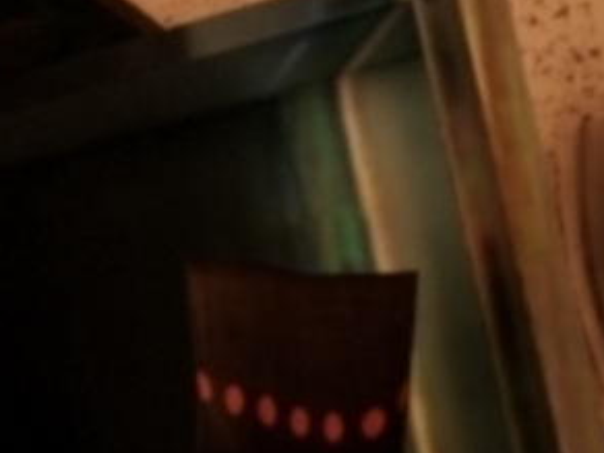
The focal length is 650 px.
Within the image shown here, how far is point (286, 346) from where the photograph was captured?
180 mm

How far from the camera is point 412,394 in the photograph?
379 mm

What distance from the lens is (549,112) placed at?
0.919 meters

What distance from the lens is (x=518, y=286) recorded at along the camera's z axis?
0.911ft

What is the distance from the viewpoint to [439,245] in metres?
0.377

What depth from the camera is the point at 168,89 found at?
0.353 m

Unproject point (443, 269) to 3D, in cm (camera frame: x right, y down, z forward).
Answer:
(8.4, 2.6, 37.6)

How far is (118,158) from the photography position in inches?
16.81

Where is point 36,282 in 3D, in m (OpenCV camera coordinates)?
(-0.172, 0.037, 0.439)

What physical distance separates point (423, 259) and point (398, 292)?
0.205 meters

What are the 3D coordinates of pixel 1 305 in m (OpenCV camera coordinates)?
(-0.197, 0.052, 0.445)

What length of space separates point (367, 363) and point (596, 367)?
838 millimetres

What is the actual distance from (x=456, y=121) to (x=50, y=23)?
0.232 meters

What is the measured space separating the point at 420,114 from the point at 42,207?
0.251m

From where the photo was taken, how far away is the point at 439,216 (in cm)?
37.8

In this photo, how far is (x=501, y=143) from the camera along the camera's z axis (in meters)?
0.260

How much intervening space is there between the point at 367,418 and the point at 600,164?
0.638 meters
